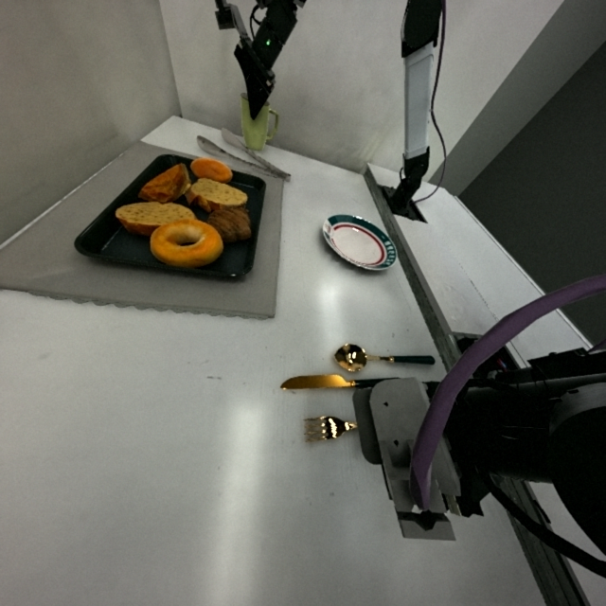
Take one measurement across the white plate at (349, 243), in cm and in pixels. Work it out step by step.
Actual size ~ 20.2 cm
Opposite edges: (323, 223), (396, 260)
Size in the image = sqrt((396 - 323)**2 + (260 - 223)**2) = 82 px
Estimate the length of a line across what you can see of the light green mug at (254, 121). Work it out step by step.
Actual size ~ 12.5 cm
Opposite edges: (241, 122), (278, 120)
Size in the image = sqrt((278 - 241)**2 + (122 - 120)**2) = 37 px
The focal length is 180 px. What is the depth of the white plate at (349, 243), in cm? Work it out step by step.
Depth = focal length * actual size / size in the image = 180 * 20.2 / 82 = 44.3 cm
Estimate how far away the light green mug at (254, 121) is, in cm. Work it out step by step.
Depth = focal length * actual size / size in the image = 180 * 12.5 / 37 = 60.8 cm
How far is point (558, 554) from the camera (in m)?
0.219
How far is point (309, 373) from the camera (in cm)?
26.6
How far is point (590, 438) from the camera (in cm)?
6.0
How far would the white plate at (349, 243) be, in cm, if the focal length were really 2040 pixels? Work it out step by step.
Depth = focal length * actual size / size in the image = 2040 * 20.2 / 82 = 502.5 cm
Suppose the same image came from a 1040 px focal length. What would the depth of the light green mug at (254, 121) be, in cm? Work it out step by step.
Depth = focal length * actual size / size in the image = 1040 * 12.5 / 37 = 351.4 cm
